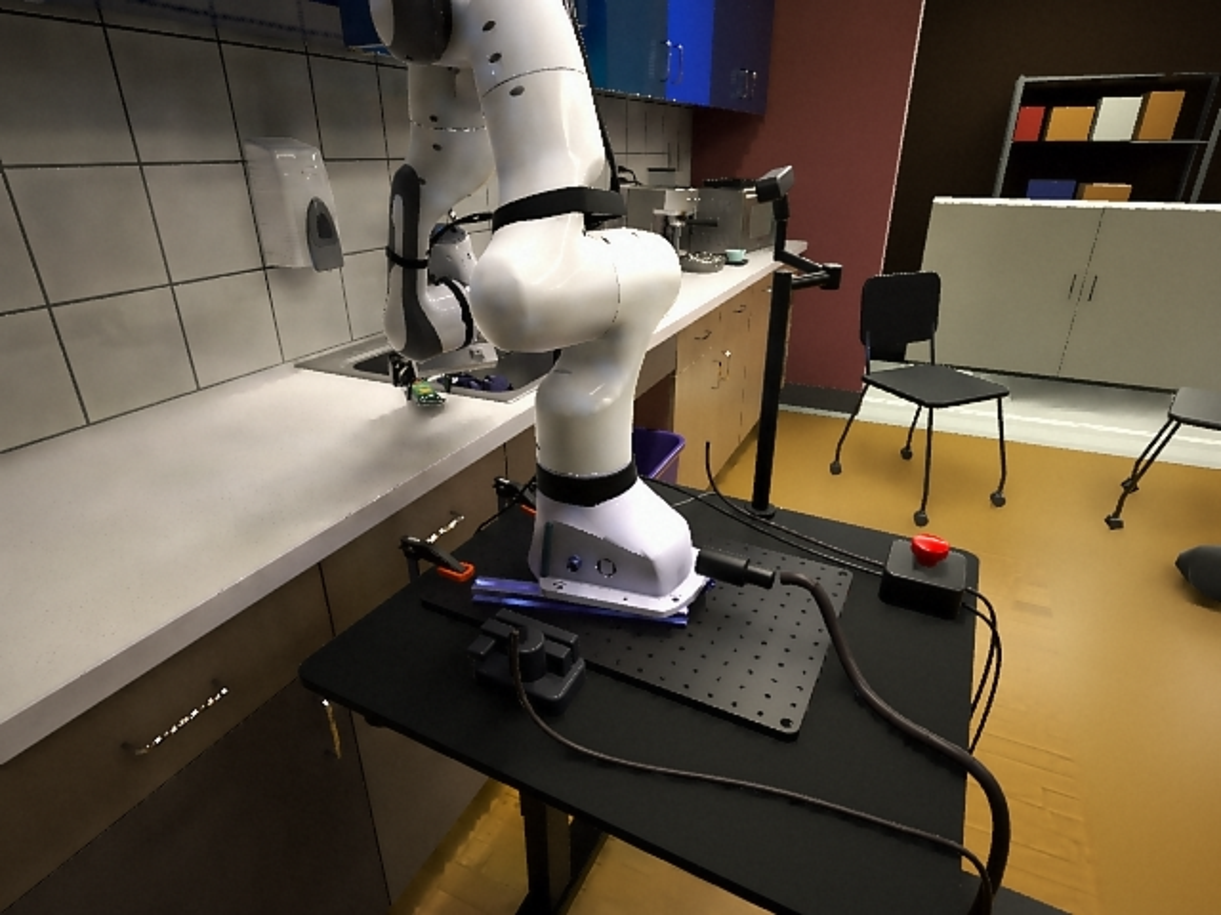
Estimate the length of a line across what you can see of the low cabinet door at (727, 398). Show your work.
Physical span ≈ 55.6 cm
Edge pixels: (723, 464), (733, 330)
Span in the image = sqrt((733 - 723)^2 + (464 - 330)^2) = 134 px
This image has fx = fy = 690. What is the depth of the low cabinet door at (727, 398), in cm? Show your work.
Distance from the camera = focal length * physical span / span in the image = 690 * 55.6 / 134 = 286.3 cm
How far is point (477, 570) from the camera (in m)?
0.874
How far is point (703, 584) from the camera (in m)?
0.799
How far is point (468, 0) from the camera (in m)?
0.657
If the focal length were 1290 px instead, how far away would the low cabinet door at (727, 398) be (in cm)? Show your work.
Distance from the camera = focal length * physical span / span in the image = 1290 * 55.6 / 134 = 535.3 cm
